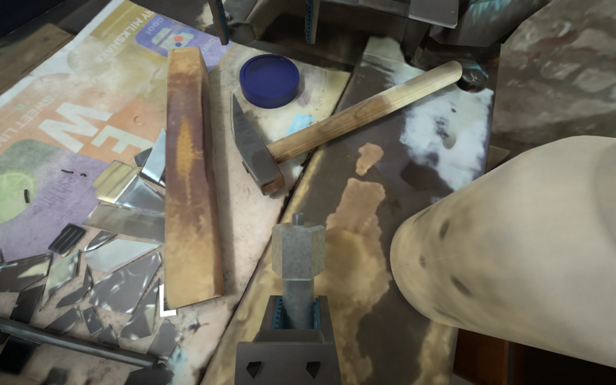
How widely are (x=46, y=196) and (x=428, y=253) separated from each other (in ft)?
1.220

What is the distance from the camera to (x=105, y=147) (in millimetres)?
272

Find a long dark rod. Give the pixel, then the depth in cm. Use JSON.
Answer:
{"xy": [92, 349], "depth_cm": 18.8}

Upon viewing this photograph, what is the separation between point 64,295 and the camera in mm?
209

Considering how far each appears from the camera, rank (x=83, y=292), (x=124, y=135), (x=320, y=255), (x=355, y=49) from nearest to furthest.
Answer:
1. (x=320, y=255)
2. (x=83, y=292)
3. (x=124, y=135)
4. (x=355, y=49)

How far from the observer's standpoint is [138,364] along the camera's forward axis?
0.611ft

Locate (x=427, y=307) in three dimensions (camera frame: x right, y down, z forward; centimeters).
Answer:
(9.5, 9.1, 18.5)

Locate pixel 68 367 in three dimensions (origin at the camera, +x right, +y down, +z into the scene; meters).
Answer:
(-0.197, 0.144, 0.191)

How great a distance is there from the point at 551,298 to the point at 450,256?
4.9 cm

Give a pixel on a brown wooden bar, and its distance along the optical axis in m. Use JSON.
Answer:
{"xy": [185, 86], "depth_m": 0.274}

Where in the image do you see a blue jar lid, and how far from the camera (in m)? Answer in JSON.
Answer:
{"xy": [272, 77], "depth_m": 0.306}

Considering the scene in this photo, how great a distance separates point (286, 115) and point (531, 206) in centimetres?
26.5

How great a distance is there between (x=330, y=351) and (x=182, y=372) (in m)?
0.201

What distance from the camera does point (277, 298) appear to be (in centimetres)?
15.3

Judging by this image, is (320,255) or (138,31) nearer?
(320,255)

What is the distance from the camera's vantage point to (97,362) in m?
0.194

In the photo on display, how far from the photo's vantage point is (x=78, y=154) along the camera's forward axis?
0.266 metres

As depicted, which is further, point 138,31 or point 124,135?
point 138,31

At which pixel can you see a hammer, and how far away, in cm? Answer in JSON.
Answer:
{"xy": [397, 96], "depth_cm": 27.5}

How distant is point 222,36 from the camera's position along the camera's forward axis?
252 mm

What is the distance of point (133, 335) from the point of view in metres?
0.201
